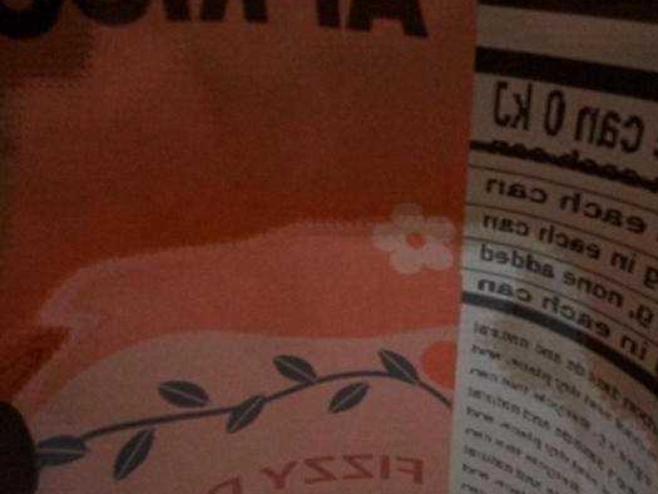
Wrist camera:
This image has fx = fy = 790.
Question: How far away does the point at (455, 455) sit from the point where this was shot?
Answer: It's about 10.1 cm away.

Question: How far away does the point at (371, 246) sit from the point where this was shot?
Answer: It's about 8.4 cm away.

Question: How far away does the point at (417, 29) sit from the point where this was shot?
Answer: It's about 6.8 cm away.

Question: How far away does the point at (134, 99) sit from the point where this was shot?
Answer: It's about 6.8 cm away.

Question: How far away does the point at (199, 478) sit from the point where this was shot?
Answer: It's about 9.9 cm away.

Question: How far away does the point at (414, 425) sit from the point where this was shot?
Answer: It's about 10.1 cm away.

